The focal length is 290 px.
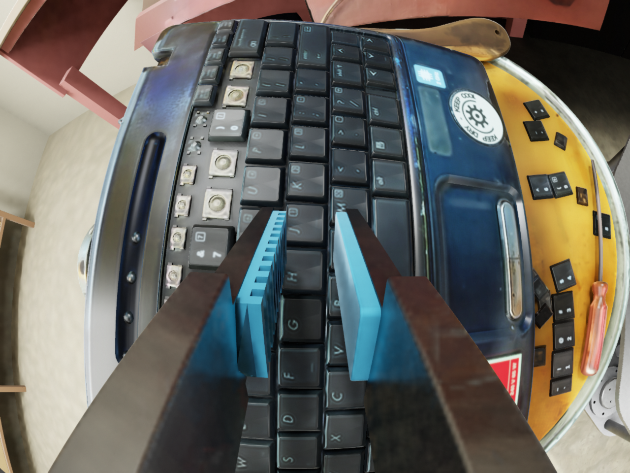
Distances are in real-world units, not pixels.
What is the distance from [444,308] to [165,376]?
0.030 meters

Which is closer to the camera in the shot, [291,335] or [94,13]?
[291,335]

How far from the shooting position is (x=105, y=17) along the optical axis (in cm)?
66.3

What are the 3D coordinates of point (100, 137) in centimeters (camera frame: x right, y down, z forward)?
(-129.9, -60.0, 138.2)

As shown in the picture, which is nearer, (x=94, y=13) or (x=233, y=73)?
(x=233, y=73)

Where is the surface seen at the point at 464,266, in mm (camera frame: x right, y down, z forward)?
(70, 14, 126)

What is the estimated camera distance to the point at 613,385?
26.6cm

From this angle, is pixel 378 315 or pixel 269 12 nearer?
pixel 378 315

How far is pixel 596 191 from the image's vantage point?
0.448 feet

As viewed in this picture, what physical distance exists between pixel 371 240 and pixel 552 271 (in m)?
0.160

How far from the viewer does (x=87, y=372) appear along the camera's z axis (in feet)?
0.306

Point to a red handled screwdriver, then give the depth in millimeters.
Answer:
(592,362), 111 millimeters

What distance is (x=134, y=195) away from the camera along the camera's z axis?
11.4cm

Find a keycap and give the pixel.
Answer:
[228, 127]

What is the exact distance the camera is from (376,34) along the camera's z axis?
153 mm

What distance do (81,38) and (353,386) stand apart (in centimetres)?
118.1

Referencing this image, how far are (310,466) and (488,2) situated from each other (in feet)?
2.007

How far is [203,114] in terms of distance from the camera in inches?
5.06

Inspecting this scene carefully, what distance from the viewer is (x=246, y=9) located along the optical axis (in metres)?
0.951
